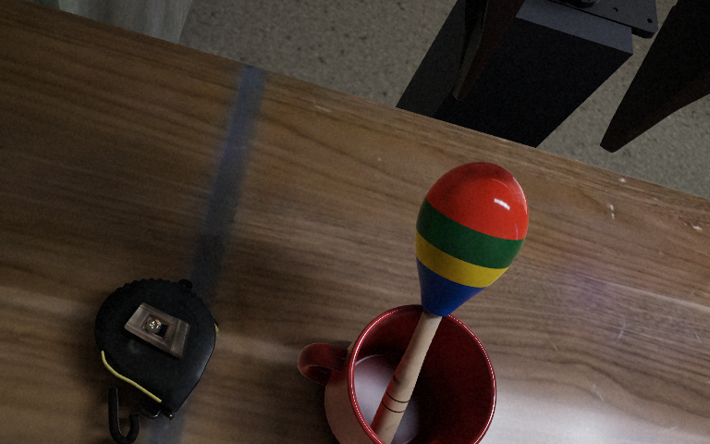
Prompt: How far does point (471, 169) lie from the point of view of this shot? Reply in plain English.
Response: The camera is 33.1 cm from point (471, 169).

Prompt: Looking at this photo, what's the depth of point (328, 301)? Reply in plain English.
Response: About 44.6 cm.

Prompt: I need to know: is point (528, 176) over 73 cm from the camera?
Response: nope

